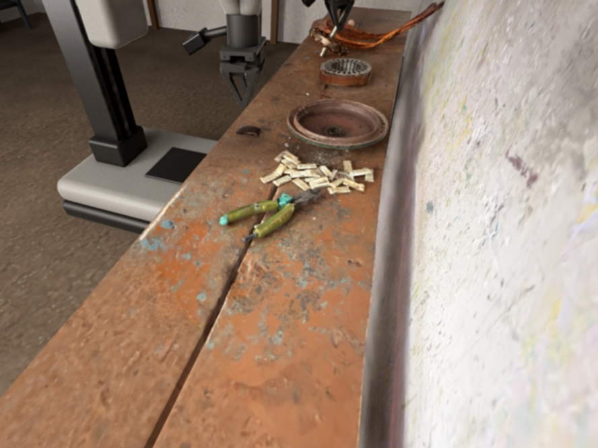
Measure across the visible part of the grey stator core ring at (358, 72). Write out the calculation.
Actual size ≈ 14.3 cm
Opposite edges: (319, 68), (370, 75)
Size in the image = √((370 − 319)² + (75 − 68)²) = 51 px
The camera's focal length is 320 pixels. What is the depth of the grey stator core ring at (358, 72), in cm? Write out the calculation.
Depth = focal length × actual size / size in the image = 320 × 14.3 / 51 = 89.7 cm
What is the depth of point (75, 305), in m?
0.984
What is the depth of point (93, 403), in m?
0.324
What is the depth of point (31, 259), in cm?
110.2
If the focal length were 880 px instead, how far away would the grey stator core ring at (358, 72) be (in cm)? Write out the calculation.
Depth = focal length × actual size / size in the image = 880 × 14.3 / 51 = 246.7 cm
